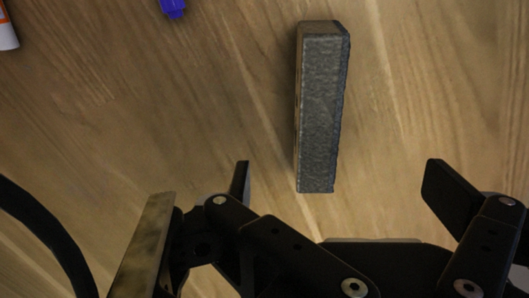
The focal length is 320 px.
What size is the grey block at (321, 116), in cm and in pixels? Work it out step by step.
True span: about 12.8 cm
Edges: (319, 193), (324, 20)
Span in the image = sqrt((324 - 319)^2 + (193 - 20)^2) = 173 px
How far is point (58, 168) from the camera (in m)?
0.315
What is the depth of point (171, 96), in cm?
27.1
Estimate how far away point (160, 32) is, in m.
0.244
